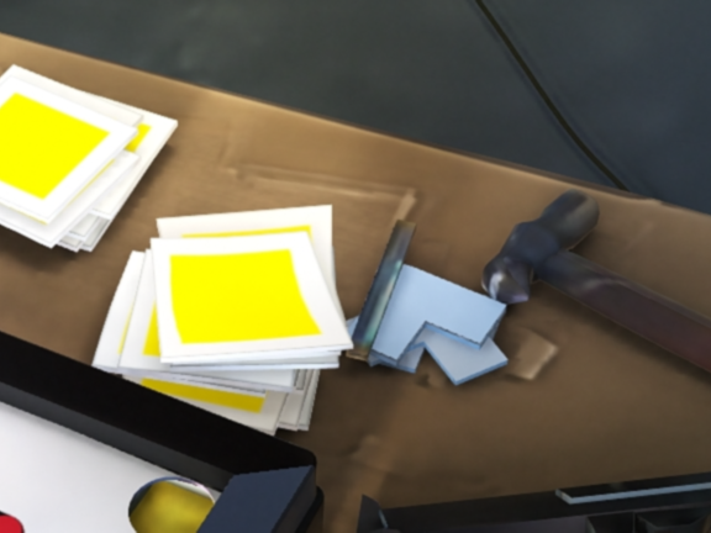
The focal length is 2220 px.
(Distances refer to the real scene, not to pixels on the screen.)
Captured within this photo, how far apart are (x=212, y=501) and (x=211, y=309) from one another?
0.405 ft

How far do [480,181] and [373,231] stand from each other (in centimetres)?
9.0

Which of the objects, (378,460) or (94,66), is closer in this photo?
(378,460)

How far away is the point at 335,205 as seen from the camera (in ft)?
4.854

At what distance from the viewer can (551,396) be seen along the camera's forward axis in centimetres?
136.4

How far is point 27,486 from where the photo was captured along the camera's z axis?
1240 mm

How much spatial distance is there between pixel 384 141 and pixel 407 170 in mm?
35

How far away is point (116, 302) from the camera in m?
1.358

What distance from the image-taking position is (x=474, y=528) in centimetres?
125.2

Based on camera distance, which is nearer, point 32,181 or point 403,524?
point 403,524

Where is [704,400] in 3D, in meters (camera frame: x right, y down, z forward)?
(0.214, 0.082, 1.366)

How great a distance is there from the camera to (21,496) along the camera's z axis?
1.235m

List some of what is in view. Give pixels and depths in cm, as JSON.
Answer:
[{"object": "red handled hammer", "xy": [670, 327], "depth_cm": 137.4}]

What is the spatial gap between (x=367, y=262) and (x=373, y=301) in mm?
60

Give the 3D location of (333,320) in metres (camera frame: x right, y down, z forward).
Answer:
(-0.013, 0.032, 1.311)

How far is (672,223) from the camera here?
1478 millimetres

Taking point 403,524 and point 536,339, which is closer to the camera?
point 403,524

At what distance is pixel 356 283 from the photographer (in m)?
1.427
